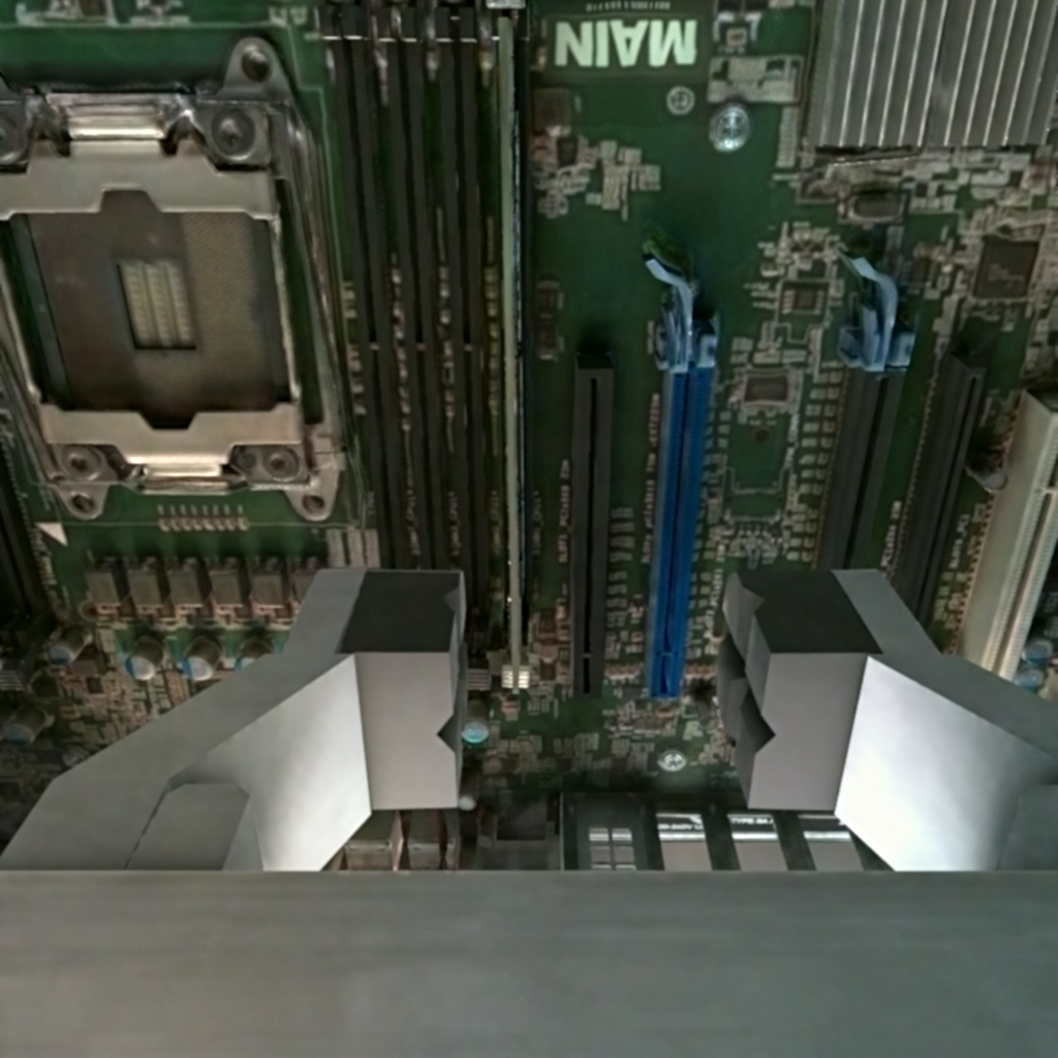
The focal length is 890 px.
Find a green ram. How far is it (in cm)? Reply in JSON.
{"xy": [514, 221], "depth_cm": 16.5}
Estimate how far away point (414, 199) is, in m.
0.18
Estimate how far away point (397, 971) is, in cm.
3.8
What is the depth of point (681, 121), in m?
0.18
